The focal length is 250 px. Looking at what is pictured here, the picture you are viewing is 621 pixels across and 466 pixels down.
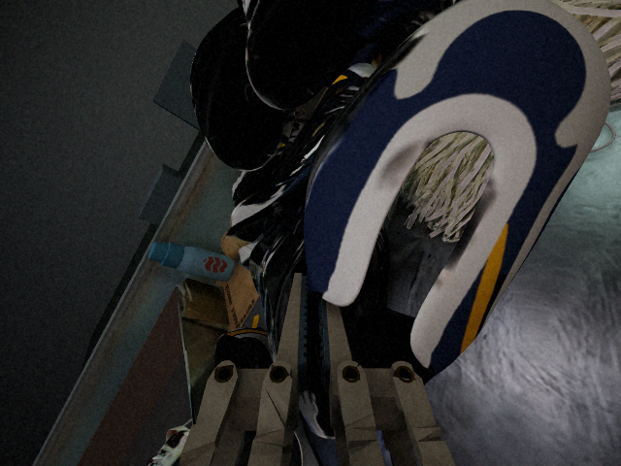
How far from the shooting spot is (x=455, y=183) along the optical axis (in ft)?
0.973

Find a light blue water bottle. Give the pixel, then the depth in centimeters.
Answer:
(221, 265), 65.0 centimeters

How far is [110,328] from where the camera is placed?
635 mm

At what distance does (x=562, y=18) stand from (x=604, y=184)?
17.6 cm

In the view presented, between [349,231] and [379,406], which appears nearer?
[379,406]

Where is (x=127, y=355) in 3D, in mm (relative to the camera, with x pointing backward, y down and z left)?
(-690, 341, 509)

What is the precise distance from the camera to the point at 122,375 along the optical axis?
70.5 cm

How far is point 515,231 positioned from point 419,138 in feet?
0.183

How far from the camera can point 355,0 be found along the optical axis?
0.365 meters

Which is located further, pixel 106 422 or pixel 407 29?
pixel 106 422

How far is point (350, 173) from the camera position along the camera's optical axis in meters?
0.124

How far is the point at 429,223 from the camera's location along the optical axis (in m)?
0.307

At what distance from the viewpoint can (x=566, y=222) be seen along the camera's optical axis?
0.734ft

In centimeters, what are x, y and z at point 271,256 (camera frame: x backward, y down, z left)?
(-28.6, 2.7, 4.5)

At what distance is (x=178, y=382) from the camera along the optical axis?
0.680 metres

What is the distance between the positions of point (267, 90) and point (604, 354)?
458 mm

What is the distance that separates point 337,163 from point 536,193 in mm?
88

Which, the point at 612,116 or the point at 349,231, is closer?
the point at 349,231
